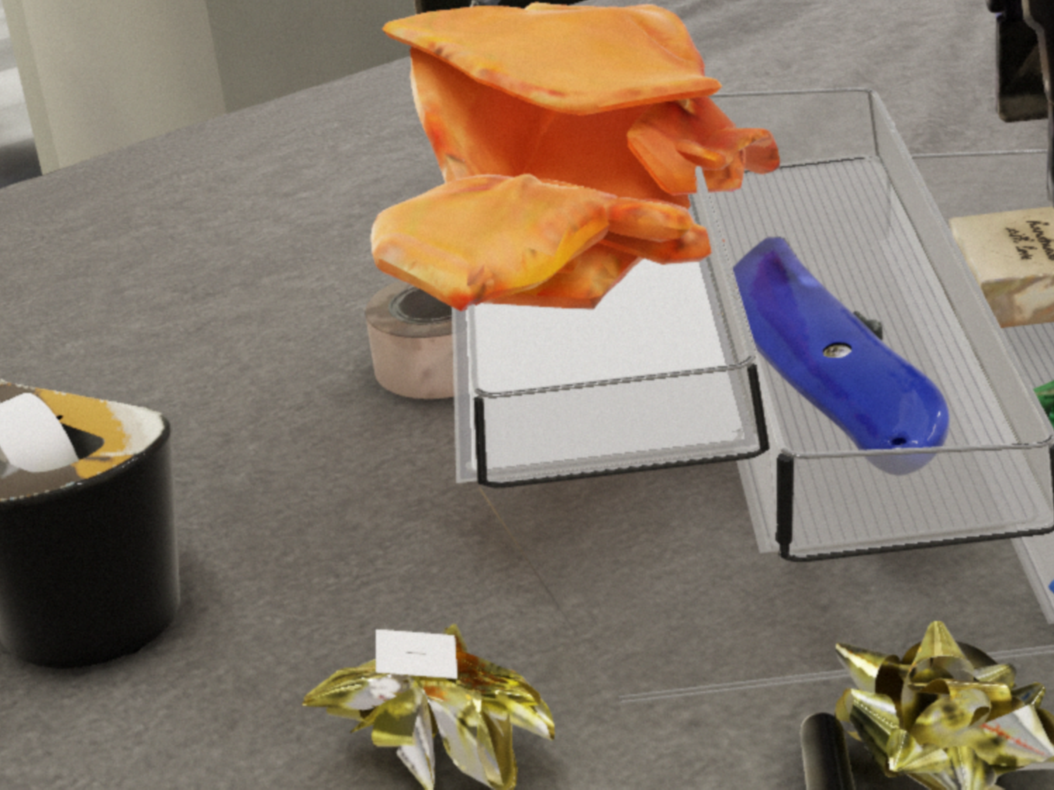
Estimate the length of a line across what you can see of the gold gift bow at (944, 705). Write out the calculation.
True size ≈ 5.1 cm
Opposite edges: (836, 705), (1041, 705)
Apparent size = 1041 - 836 = 205 px
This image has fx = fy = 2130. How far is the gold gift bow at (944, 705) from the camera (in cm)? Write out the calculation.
Depth = focal length · true size / apparent size = 2130 · 5.1 / 205 = 53.0 cm
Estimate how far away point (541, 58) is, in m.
0.660
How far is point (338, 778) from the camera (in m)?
0.564
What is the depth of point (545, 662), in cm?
59.9
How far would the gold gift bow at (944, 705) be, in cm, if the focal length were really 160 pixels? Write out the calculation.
Depth = focal length · true size / apparent size = 160 · 5.1 / 205 = 4.0 cm
